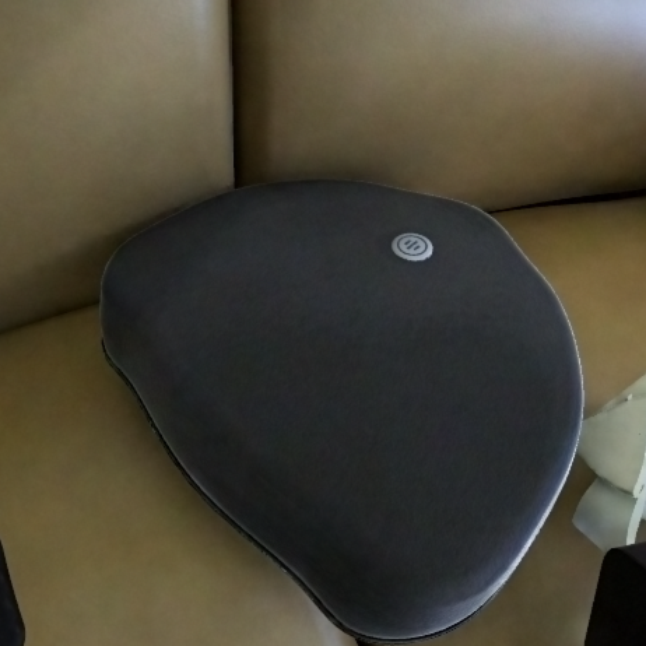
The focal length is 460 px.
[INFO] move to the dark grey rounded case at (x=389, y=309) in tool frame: Right 3.0 cm, up 4.9 cm and forward 13.9 cm
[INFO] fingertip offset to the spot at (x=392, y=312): Right 3.1 cm, up 4.8 cm and forward 13.8 cm
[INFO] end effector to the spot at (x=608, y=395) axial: 22.5 cm
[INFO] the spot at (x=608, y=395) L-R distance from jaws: Right 20.4 cm
